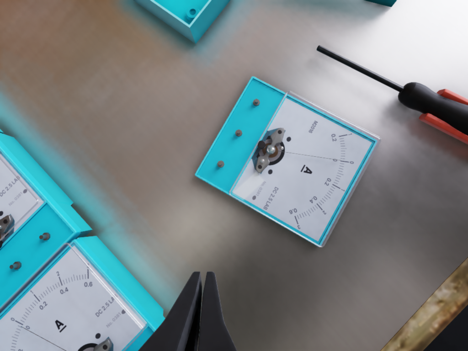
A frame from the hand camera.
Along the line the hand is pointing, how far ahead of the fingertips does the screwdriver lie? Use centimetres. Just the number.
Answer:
10.9
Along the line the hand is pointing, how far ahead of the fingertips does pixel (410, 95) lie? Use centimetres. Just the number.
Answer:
12.0
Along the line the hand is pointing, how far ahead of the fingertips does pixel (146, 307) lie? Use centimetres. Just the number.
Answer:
3.4
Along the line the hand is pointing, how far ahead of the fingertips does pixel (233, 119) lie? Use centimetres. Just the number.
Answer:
13.0
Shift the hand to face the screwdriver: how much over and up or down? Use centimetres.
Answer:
right 17.2 and up 4.8
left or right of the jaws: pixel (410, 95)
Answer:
right
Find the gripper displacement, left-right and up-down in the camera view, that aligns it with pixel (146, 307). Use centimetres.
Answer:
left 5.0 and down 7.5
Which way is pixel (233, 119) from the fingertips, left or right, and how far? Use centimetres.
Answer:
right 1.4
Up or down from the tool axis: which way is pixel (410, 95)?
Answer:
up
